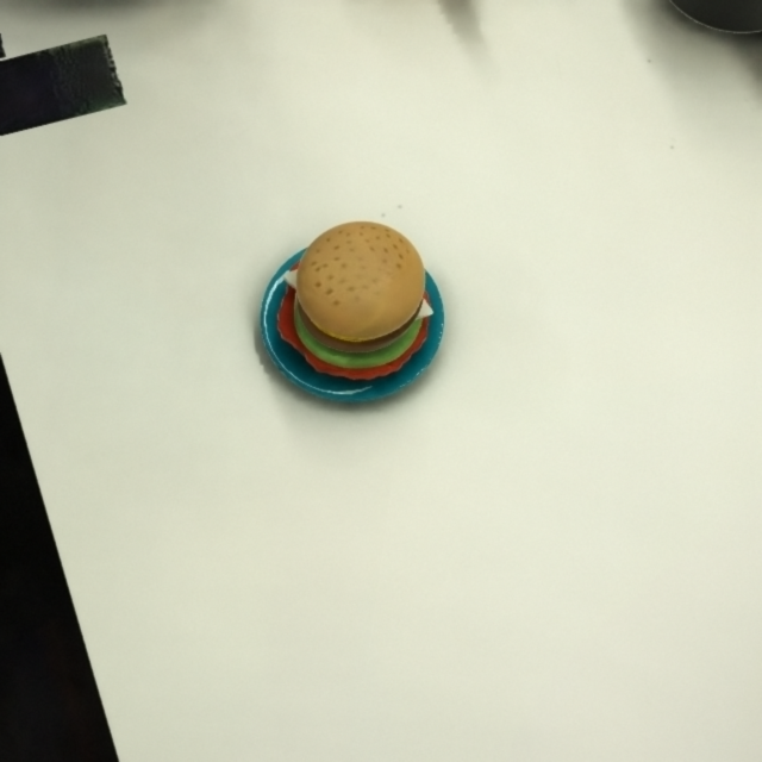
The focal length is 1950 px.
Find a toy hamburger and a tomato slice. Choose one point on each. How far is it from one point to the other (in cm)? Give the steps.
Toy hamburger: at (379, 270), depth: about 98.4 cm
Tomato slice: at (289, 326), depth: about 101.9 cm
Offset across the image: about 5.4 cm
Depth offset = 101.9 - 98.4 = 3.5 cm
Straight-line distance = sqrt(offset across the image^2 + depth offset^2) = sqrt(5.4^2 + 3.5^2) = 6.4 cm
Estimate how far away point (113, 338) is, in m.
1.047
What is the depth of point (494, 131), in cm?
110.5
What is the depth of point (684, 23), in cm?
113.9
